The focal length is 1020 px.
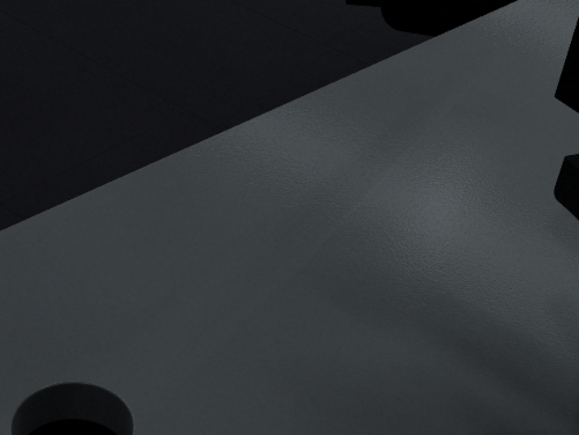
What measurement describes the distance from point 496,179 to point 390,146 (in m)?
0.072

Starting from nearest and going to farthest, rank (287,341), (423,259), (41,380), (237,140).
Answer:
1. (41,380)
2. (287,341)
3. (423,259)
4. (237,140)

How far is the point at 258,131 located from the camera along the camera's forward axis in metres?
0.667

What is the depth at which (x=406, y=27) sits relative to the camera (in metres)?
1.597

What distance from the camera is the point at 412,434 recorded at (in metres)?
0.469

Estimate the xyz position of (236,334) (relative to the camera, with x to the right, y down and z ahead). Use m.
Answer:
(-0.026, 0.058, 0.506)

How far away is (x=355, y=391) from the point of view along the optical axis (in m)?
0.486

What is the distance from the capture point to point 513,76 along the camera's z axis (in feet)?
2.586

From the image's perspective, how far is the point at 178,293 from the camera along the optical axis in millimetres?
525

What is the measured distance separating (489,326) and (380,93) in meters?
0.246

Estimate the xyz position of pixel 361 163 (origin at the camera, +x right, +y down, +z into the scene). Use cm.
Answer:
(4.6, -3.4, 65.4)

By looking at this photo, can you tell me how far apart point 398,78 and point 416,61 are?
0.115ft

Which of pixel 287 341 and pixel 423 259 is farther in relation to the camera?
pixel 423 259

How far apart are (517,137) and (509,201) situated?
0.280 feet

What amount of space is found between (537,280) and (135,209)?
23.2cm

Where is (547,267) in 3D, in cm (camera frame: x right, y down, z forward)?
(14.9, 2.9, 59.2)

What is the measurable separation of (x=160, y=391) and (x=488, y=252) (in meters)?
0.225

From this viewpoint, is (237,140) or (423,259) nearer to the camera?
(423,259)

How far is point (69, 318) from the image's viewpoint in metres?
0.497

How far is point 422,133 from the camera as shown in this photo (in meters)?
0.697

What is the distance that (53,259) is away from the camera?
531mm

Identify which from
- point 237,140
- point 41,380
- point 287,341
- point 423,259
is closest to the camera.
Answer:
point 41,380
